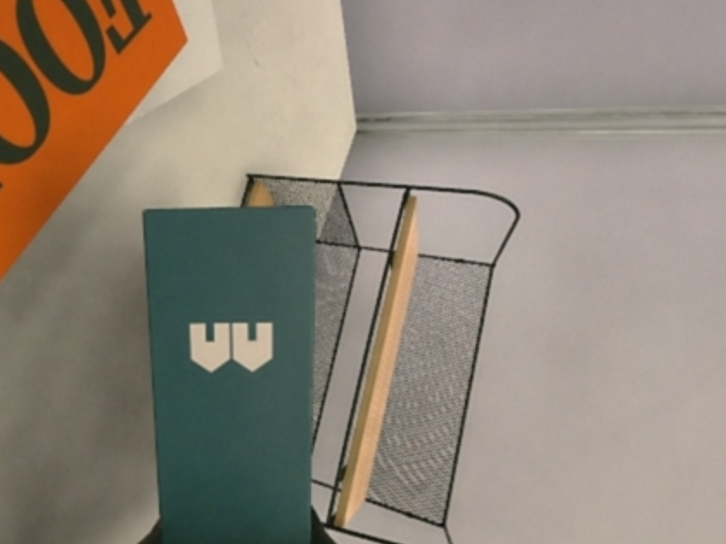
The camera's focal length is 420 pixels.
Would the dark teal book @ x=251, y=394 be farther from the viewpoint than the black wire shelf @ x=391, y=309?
No.
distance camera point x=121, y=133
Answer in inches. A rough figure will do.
10 in.
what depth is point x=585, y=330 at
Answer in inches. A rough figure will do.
25 in.
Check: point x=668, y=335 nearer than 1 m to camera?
Yes.
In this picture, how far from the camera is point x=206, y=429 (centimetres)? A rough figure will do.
9 cm.
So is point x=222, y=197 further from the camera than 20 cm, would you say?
Yes.
